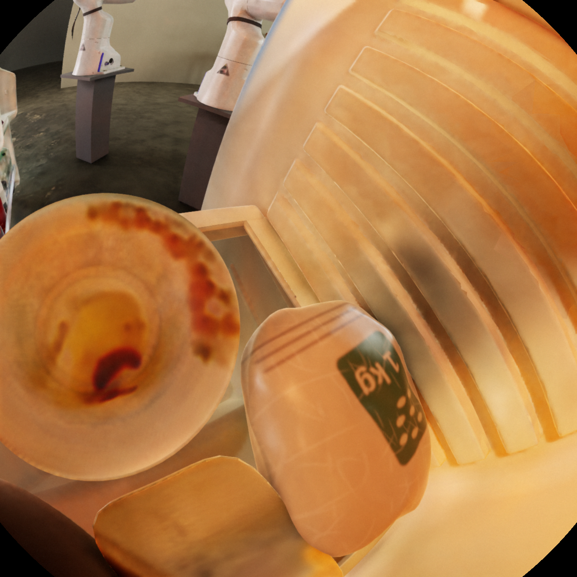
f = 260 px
Q1. What is the distance between the camera and the round food container at (83, 288)? Report lengths in m.
A1. 0.150 m

Q2. I'd like the distance from the camera to the food bag at (326, 433). Report lengths in m.
A2. 0.114 m

Q3. For this image, determine the depth of pixel (476, 232). Report lengths in m.
A3. 0.119 m

Q4. How far is the round food container at (83, 288) located from the food bag at (326, 433)? Report lengths in m.
A4. 0.192 m

